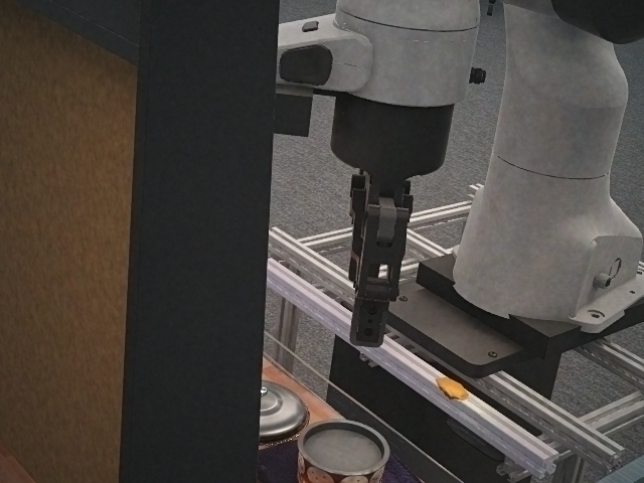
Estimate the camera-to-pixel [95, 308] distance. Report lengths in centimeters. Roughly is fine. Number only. 61
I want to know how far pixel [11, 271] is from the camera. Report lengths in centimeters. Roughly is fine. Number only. 70
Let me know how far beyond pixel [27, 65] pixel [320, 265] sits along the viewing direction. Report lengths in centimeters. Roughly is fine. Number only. 49
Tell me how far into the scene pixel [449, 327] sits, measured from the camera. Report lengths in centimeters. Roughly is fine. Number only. 99
